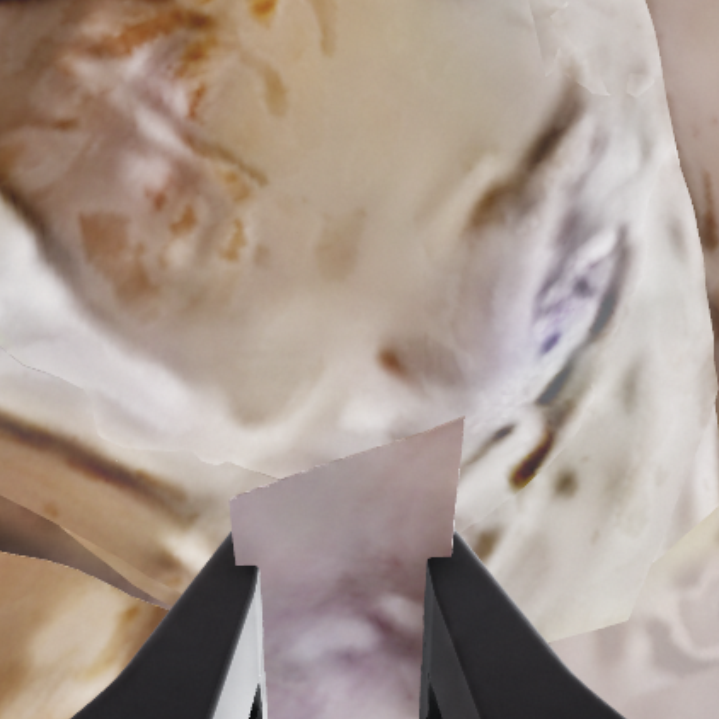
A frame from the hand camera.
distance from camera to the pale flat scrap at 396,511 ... 9.7 cm.
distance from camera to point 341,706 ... 10.9 cm.
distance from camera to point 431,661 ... 9.6 cm.
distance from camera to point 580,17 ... 19.5 cm.
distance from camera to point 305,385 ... 16.8 cm.
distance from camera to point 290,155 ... 17.8 cm.
